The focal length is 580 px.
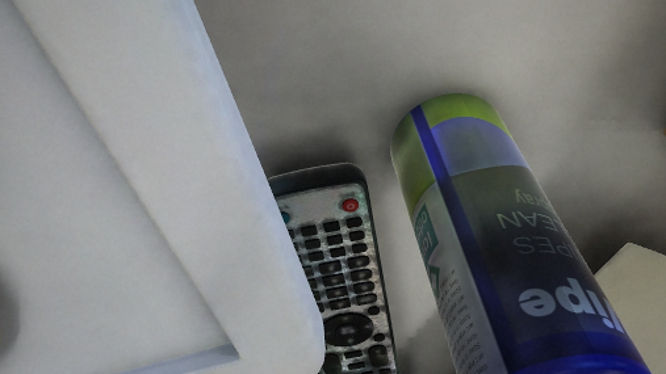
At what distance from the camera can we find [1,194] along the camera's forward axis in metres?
0.115

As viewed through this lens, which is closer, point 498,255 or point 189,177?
point 189,177

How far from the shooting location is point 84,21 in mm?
91

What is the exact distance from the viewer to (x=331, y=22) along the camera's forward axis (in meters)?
0.222

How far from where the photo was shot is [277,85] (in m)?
0.237

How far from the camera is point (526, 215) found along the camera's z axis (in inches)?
7.39

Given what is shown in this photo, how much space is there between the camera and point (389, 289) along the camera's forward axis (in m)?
0.328

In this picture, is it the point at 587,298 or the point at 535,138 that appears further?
the point at 535,138

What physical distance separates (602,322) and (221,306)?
4.02 inches

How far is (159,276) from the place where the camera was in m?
0.135

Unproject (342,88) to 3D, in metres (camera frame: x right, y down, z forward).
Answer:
(0.004, -0.041, 0.241)

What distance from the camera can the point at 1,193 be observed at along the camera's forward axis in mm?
115

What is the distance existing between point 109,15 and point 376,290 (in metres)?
0.228

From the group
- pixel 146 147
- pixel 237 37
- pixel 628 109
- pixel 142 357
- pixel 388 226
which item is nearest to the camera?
pixel 146 147

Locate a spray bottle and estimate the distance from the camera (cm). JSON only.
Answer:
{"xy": [520, 294], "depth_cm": 16.4}

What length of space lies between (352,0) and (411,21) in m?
0.025

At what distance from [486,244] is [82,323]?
119mm

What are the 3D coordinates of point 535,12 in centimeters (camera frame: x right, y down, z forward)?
(7.9, -6.8, 22.9)
